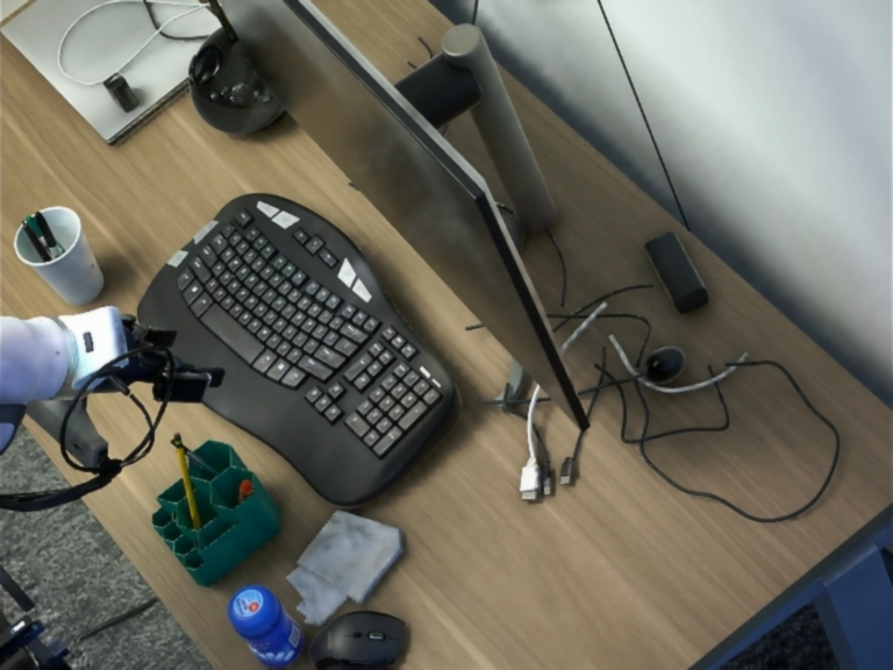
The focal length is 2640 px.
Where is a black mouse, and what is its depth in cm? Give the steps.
Location: (342, 646)
Opposite edges: (313, 640), (403, 640)
Size in the image = 403 - 313 = 90 px
True size ≈ 10.0 cm
Depth = focal length × true size / size in the image = 2640 × 10.0 / 90 = 293.3 cm
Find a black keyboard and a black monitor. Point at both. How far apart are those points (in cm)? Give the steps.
Black keyboard: at (328, 314), depth ≈ 311.3 cm
Black monitor: at (409, 148), depth ≈ 266.4 cm
Difference across the image ≈ 19.3 cm
Depth difference = 311.3 - 266.4 = 44.9 cm
Total distance = √(difference across the image² + depth difference²) = √(19.3² + 44.9²) = 48.9 cm
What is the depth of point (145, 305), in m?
3.253
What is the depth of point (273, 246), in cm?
320.3
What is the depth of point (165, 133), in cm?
344.1
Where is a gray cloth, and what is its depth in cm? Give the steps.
Location: (323, 572)
Opposite edges: (305, 615), (375, 521)
Size in the image = √((375 - 305)² + (615 - 521)²) = 117 px
True size ≈ 13.2 cm
Depth = focal length × true size / size in the image = 2640 × 13.2 / 117 = 297.8 cm
